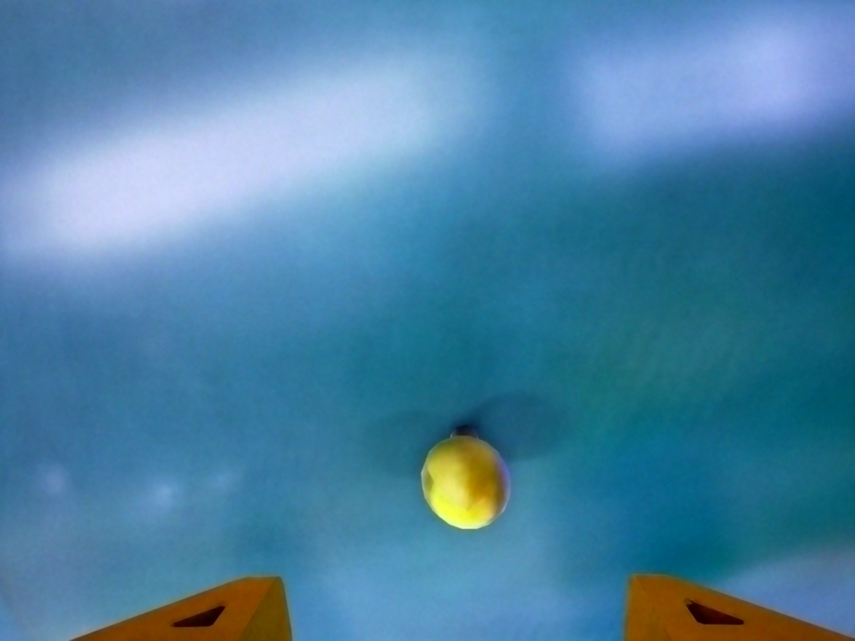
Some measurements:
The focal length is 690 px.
the small yellow ball forward offset from fingertips along the approach axis: 5.8 centimetres
the small yellow ball offset from gripper (L/R): 0.4 centimetres right
